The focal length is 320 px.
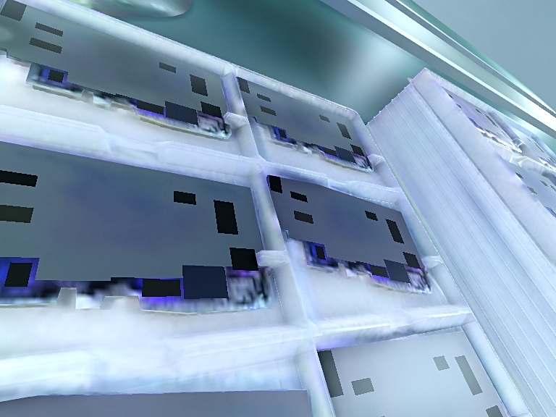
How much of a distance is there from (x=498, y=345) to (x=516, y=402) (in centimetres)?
4.4

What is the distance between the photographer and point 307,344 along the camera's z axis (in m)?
0.106

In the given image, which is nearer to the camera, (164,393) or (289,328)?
(164,393)

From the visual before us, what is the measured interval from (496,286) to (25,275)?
0.224 m

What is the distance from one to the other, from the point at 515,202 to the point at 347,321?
14.1 centimetres

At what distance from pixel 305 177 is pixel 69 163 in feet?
0.335

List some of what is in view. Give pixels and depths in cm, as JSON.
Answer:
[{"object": "board", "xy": [333, 216], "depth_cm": 16.0}]

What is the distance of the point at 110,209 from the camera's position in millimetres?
102

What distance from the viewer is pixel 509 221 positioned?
0.190m

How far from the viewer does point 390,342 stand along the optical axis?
5.11 inches

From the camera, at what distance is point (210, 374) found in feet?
0.298

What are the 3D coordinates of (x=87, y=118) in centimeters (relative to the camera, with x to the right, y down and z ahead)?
(-7.3, -3.5, 12.2)

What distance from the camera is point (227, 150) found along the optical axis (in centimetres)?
15.3

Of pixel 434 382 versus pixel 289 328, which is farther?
pixel 434 382

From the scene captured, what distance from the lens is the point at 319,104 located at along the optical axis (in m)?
0.230

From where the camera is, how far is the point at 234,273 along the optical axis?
0.111 metres

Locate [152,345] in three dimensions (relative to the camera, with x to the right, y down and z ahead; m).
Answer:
(-0.034, 0.038, 0.087)
